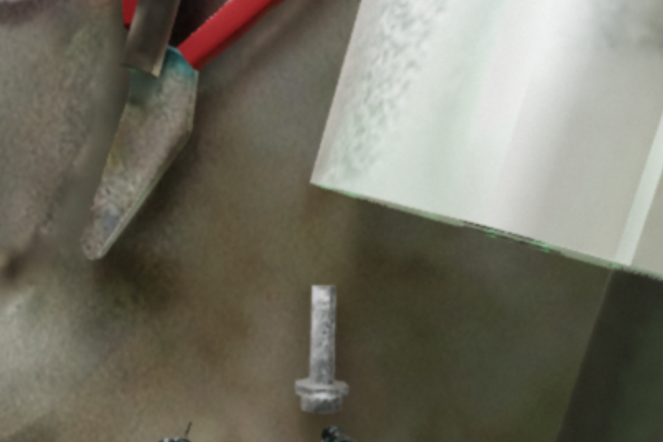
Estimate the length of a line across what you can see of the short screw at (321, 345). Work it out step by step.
Physical size ≈ 2.9 cm
Edge pixels: (321, 285), (321, 413)
Size in the image = 413 - 285 = 128 px
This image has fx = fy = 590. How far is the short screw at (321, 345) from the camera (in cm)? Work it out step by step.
Depth = focal length × physical size / size in the image = 590 × 2.9 / 128 = 13.4 cm
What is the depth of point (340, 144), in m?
0.087
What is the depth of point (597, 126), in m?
0.059
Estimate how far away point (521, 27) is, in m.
0.061
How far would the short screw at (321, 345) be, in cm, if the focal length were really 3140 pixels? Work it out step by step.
Depth = focal length × physical size / size in the image = 3140 × 2.9 / 128 = 71.1 cm
